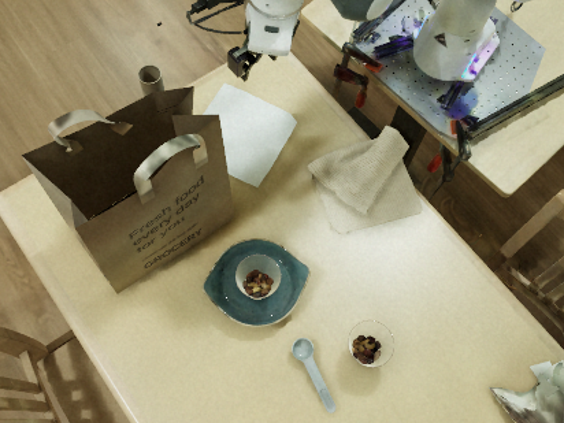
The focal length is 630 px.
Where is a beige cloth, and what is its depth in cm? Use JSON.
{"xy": [347, 173], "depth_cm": 139.9}
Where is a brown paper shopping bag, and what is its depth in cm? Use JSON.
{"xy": [151, 127], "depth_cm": 116.8}
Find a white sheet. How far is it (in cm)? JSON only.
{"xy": [238, 111], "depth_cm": 146.8}
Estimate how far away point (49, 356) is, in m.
1.526
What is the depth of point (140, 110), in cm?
108.8
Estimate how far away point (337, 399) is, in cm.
120.9
